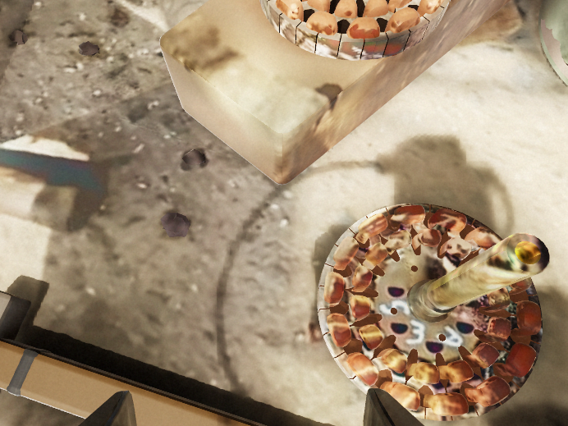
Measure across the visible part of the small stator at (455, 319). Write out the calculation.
Real size ≈ 13.4 cm
Edge pixels: (320, 277), (540, 346)
Size in pixels = √((540 − 320)² + (346 − 277)²) = 231 px
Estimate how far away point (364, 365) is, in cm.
23.5
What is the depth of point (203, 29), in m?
0.263
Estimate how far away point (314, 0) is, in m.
0.242
